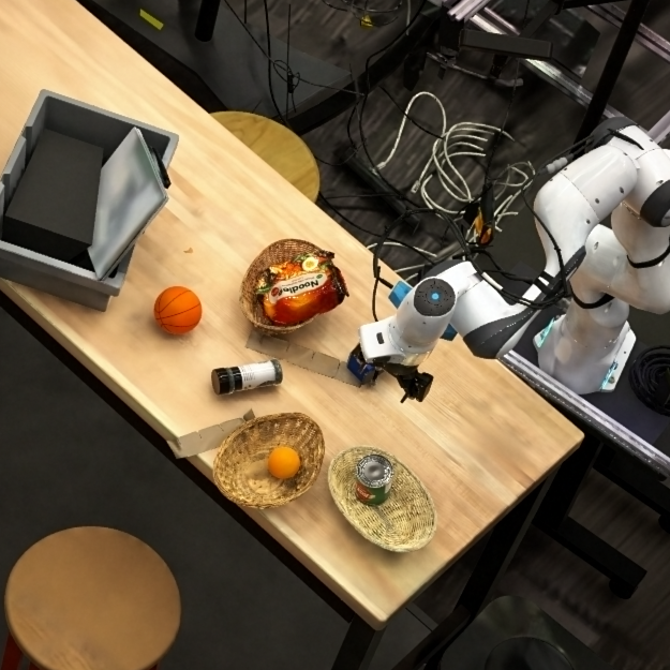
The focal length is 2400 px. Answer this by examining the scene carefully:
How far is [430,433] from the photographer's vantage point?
445.5cm

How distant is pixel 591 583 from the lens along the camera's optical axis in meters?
5.529

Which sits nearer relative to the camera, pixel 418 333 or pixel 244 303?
pixel 418 333

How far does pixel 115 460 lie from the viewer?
17.963 feet

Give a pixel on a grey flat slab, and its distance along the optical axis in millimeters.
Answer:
(135, 162), 4423 millimeters

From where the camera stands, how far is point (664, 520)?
5.626m

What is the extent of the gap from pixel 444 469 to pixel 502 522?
397mm

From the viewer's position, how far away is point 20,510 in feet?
17.558

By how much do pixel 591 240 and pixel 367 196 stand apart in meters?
1.703

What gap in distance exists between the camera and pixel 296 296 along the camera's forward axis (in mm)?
4471

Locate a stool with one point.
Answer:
(72, 593)

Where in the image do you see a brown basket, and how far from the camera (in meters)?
[243,473], 4.316 meters

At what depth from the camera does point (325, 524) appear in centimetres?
429.7

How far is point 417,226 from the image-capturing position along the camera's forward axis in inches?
237.53

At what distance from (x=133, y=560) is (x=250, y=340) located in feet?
1.562

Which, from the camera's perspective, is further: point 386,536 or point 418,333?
point 386,536

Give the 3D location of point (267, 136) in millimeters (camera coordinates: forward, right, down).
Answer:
(5188, -146, -429)

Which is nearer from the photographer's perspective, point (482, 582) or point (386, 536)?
point (386, 536)

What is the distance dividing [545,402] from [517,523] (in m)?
0.311

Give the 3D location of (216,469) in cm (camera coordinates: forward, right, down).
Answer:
(424.4, -21.0, 23.7)

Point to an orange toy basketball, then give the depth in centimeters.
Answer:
[184,306], 441.1 centimeters

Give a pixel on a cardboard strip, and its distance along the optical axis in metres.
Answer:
(306,356), 4.495 metres

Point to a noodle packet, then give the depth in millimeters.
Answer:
[299,286], 4491 millimeters
